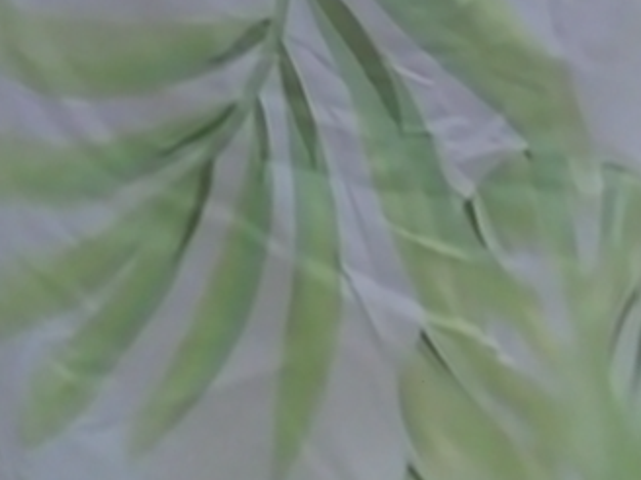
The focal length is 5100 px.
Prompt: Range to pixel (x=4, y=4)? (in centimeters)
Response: It's 206 cm away.

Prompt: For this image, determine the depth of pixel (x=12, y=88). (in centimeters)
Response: 207 cm, roughly.

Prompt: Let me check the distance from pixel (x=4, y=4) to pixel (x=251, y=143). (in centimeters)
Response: 12 cm or so.

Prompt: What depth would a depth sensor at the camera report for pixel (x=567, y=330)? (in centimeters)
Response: Approximately 201 cm.

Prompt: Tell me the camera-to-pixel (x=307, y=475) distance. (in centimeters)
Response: 208 cm.

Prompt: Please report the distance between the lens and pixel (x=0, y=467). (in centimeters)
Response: I'd estimate 218 cm.

